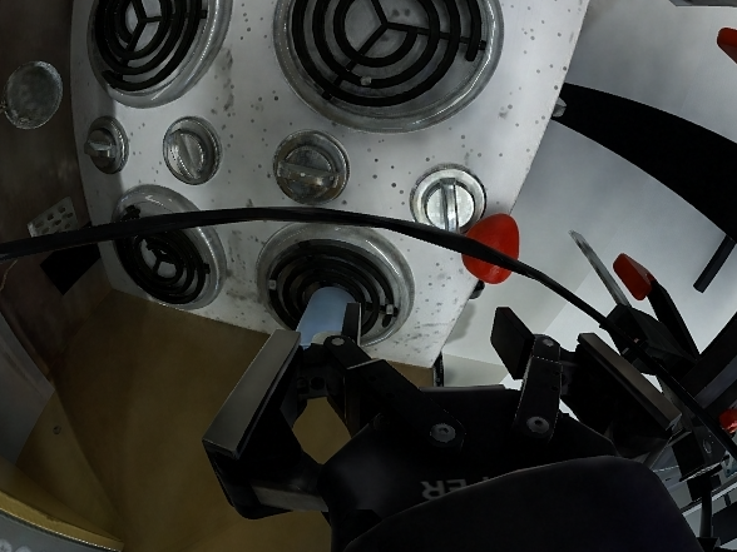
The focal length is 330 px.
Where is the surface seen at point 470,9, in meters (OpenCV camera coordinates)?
(0.052, -0.141, 0.126)

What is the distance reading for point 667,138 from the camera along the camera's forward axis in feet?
0.699

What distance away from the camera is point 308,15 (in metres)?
0.144

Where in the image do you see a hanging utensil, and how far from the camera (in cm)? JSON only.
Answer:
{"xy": [52, 110], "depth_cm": 12.1}

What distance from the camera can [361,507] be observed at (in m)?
0.055

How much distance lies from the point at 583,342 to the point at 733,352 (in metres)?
0.112

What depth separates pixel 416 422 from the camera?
0.072m

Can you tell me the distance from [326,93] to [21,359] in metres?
0.316

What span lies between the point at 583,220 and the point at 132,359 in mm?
1018

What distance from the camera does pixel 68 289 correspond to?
234mm

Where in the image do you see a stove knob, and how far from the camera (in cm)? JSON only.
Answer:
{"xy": [446, 207], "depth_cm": 19.8}

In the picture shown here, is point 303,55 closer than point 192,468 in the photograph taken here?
Yes

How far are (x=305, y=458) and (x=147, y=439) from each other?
9.00 inches

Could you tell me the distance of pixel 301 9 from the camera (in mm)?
134

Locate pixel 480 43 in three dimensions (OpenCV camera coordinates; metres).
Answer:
(0.060, -0.128, 0.140)

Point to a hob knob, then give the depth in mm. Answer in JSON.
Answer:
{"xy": [313, 173], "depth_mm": 196}

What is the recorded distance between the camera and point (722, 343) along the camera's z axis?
0.331 ft

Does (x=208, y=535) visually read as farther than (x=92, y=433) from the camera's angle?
No

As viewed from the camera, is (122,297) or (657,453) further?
(122,297)

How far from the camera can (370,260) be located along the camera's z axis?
9.35 inches
